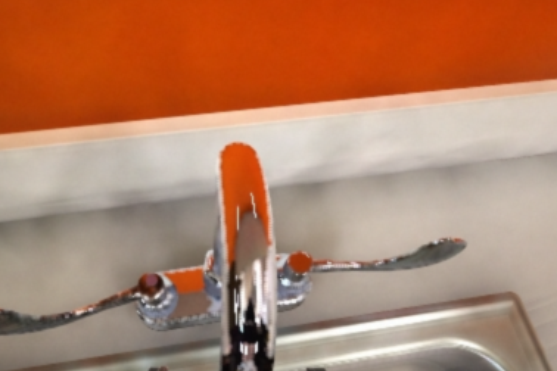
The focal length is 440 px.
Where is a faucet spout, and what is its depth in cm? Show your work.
Pixel: (235, 199)
Edge pixels: (221, 283), (276, 284)
Size in the image = sqrt((276 - 221)^2 + (284 - 283)^2) = 55 px
Physical size ≈ 1.6 cm
Depth = focal length * physical size / size in the image = 440 * 1.6 / 55 = 12.8 cm
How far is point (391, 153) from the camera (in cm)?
38.4
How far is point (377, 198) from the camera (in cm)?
40.6
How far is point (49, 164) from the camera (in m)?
0.313
